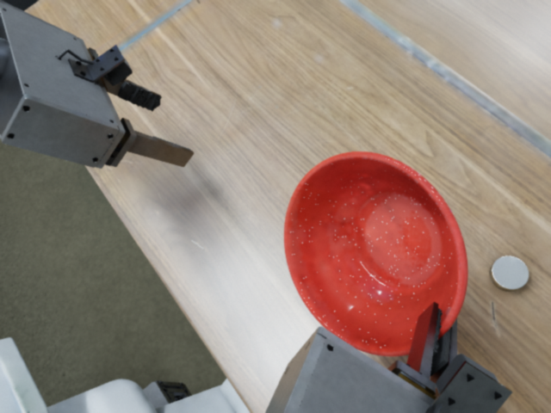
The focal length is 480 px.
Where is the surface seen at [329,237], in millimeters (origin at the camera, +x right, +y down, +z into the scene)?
(48, 27, 426)

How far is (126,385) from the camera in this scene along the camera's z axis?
2.587ft

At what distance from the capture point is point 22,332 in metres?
1.587

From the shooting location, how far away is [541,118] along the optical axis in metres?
0.596

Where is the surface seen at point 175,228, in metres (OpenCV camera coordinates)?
(-0.134, 0.029, 0.639)

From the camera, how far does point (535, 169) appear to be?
574 mm

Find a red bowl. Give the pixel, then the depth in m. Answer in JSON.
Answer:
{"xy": [360, 228], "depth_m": 0.422}

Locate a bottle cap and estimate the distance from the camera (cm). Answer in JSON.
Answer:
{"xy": [512, 276], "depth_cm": 52.2}

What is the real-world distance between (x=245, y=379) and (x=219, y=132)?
33.5cm

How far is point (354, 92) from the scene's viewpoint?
2.176 feet

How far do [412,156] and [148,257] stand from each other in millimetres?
369

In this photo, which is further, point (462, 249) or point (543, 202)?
point (543, 202)

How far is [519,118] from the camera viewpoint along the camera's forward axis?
23.70 inches

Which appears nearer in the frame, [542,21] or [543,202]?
[543,202]

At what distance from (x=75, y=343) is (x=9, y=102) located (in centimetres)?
135.8

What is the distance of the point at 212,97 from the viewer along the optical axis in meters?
0.708

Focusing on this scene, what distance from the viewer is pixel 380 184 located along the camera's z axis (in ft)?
1.283

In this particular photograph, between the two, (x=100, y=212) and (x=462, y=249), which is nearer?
(x=462, y=249)

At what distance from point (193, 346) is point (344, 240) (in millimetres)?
1149
